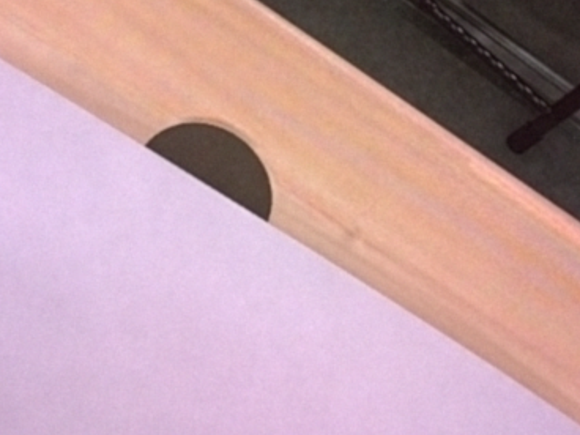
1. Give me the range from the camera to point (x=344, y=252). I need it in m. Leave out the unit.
0.421
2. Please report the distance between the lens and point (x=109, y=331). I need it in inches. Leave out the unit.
13.7
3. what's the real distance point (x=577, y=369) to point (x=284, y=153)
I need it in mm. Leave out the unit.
156
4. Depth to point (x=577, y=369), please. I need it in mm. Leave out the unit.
446
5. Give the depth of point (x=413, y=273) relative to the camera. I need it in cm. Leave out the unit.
43.0
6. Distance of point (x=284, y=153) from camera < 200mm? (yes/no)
No
